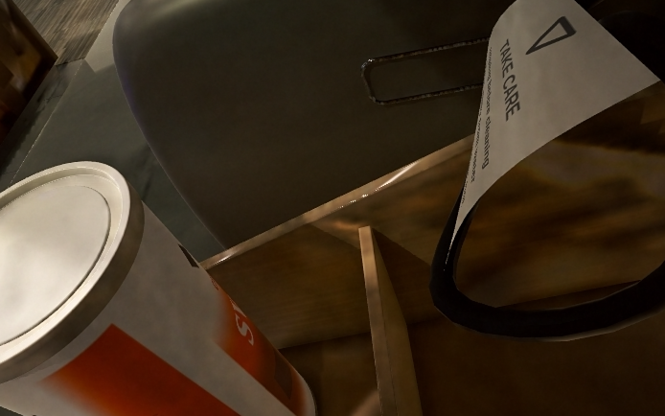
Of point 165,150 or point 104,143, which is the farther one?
point 104,143

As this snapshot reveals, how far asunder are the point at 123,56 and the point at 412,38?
0.121 metres

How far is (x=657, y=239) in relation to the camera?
0.772ft

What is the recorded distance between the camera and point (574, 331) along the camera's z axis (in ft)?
0.356

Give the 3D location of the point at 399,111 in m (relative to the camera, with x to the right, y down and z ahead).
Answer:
(0.029, -0.042, 0.212)

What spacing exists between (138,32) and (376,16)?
0.314 ft

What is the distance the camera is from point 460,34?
7.21 inches

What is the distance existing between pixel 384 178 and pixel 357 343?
127 mm

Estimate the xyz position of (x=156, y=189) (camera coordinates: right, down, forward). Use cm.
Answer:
(-16.8, -1.8, 45.4)

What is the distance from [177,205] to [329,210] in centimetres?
26.2

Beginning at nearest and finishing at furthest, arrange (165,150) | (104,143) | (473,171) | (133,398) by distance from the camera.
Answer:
(473,171) → (133,398) → (165,150) → (104,143)

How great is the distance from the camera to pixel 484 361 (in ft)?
0.848

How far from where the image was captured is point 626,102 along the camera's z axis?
173 millimetres

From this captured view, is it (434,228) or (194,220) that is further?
(194,220)

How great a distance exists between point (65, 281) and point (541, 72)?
0.131 metres

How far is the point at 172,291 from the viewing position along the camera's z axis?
0.152m

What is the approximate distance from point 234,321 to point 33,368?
3.14 inches

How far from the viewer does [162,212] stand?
16.92 inches

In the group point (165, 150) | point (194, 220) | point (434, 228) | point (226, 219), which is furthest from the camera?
point (194, 220)

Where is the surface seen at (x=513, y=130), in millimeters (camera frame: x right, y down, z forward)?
(38, -16, 101)

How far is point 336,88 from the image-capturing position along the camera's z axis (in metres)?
0.205

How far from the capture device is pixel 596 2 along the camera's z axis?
0.145 meters

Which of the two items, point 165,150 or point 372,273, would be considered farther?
point 165,150
